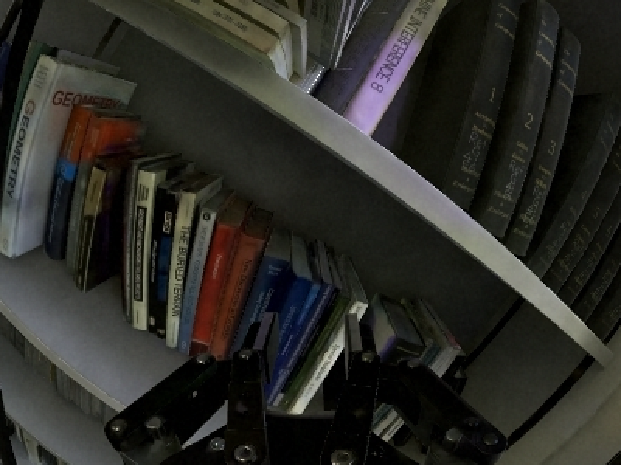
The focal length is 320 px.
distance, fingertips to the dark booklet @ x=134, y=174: 0.306 meters
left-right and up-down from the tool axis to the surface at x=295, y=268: Left 0.029 meters, down 0.047 meters
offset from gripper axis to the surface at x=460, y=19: Right 0.188 meters, up 0.285 meters
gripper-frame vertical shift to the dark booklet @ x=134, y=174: Up 0.077 meters
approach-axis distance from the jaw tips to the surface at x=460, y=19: 0.236 meters
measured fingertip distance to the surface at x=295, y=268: 0.216 meters
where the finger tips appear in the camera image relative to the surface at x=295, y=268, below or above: Below
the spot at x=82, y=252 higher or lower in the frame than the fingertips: Higher
